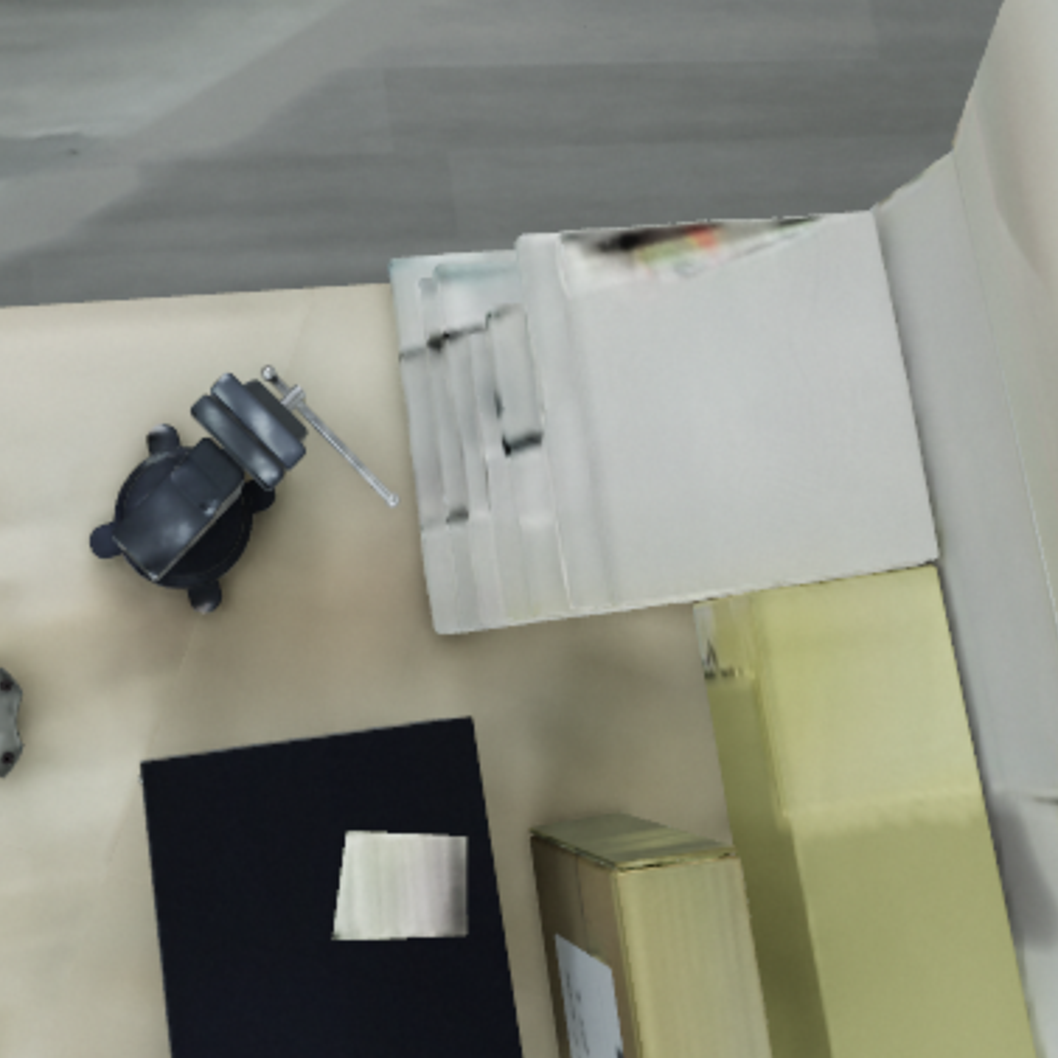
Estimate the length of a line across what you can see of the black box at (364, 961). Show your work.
Real size ≈ 25.4 cm
Opposite edges: (162, 991), (504, 942)
Apparent size = √((504 - 162)² + (991 - 942)²) = 345 px
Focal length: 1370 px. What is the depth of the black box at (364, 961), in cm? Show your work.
Depth = focal length × real size / apparent size = 1370 × 25.4 / 345 = 100.9 cm
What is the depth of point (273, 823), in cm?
102.7
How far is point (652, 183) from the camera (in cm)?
237.7
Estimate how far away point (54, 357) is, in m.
1.206
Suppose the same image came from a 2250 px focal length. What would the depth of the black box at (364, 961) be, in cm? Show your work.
Depth = focal length × real size / apparent size = 2250 × 25.4 / 345 = 165.7 cm
